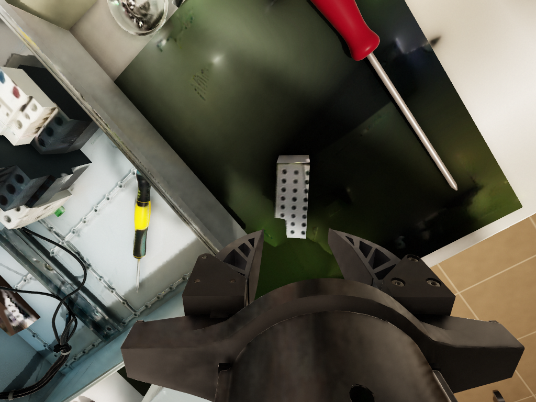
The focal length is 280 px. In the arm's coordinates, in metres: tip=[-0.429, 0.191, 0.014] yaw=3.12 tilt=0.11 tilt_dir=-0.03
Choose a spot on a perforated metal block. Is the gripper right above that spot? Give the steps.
Perforated metal block: at (298, 185)
Spot straight below the gripper: (297, 198)
Gap right in the picture ≈ 0.001 m
Gap up in the picture ≈ 0.013 m
Picture right, in the arm's axes = (cos(yaw), sin(yaw)) = (cos(3.12), sin(3.12)) = (-1.000, 0.022)
Picture up, in the arm's axes = (-sin(yaw), cos(yaw)) = (-0.022, -1.000)
Move = gap right × picture right + gap up × picture up = 0.001 × (-1.000, 0.022) + 0.013 × (-0.022, -1.000) = (-0.001, -0.013) m
Goal = tip + move = (-0.429, 0.191) + (-0.001, -0.013) = (-0.430, 0.178) m
Distance to move = √((-0.001)² + (-0.013)²) = 0.013 m
Lined up (within 0.02 m)? 0.013 < 0.02, so yes
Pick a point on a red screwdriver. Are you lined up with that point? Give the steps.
Red screwdriver: at (336, 11)
Spot straight below the gripper: (297, 198)
Gap right in the picture ≈ 0.024 m
Gap up in the picture ≈ 0.147 m
Picture right, in the arm's axes = (cos(yaw), sin(yaw)) = (cos(3.12), sin(3.12)) = (-1.000, 0.022)
Picture up, in the arm's axes = (-sin(yaw), cos(yaw)) = (-0.022, -1.000)
Move = gap right × picture right + gap up × picture up = 0.024 × (-1.000, 0.022) + 0.147 × (-0.022, -1.000) = (-0.027, -0.146) m
Goal = tip + move = (-0.429, 0.191) + (-0.027, -0.146) = (-0.456, 0.045) m
Distance to move = √((-0.027)² + (-0.146)²) = 0.148 m
Lined up (within 0.02 m)? 0.148 ≥ 0.02, so no
